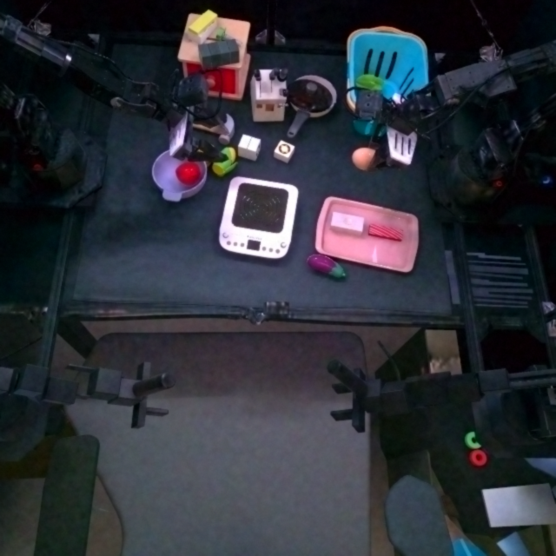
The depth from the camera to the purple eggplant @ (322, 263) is 42.9 inches.
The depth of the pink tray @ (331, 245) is 45.0 inches.
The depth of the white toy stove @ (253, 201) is 44.8 inches.
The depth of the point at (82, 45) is 34.3 inches.
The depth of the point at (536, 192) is 45.4 inches.
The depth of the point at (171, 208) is 45.4 inches.
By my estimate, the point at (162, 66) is 51.9 inches from the camera.
